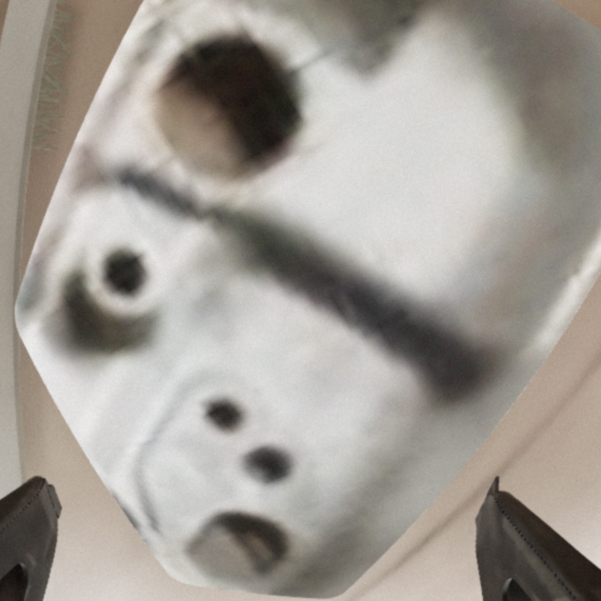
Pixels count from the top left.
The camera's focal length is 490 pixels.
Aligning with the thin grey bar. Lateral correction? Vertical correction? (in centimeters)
left: 5.6 / up: 6.4
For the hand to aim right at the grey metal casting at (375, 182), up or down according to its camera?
up
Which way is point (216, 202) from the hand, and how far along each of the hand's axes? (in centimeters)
left: 0.7 / up: 6.4 / forward: 0.7
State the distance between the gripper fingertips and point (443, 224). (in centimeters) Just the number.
6.8
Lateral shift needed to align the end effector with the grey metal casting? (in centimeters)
right: 1.7
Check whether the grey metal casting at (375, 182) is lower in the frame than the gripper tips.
no
